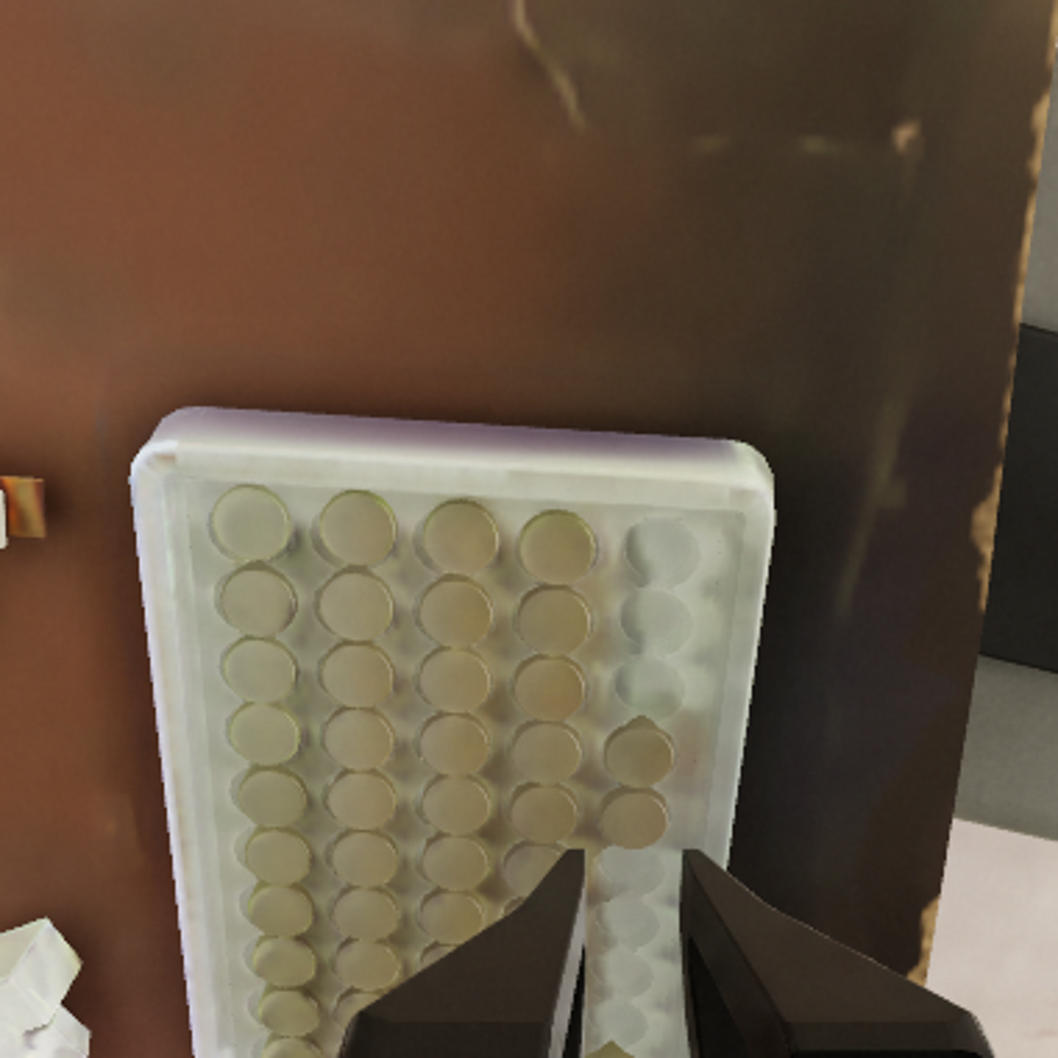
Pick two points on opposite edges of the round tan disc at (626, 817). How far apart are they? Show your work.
Real span ≈ 1.1 cm
Endpoints: (599, 817), (667, 817)
Span in the image = 667 − 599 = 68 px
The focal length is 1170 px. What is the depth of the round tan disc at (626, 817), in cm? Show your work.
Depth = focal length × real span / span in the image = 1170 × 1.1 / 68 = 18.9 cm
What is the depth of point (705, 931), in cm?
15.3
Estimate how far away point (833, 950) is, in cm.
12.9
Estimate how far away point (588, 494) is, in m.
0.169
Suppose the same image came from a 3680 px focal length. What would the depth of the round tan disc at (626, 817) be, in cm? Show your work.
Depth = focal length × real span / span in the image = 3680 × 1.1 / 68 = 59.5 cm
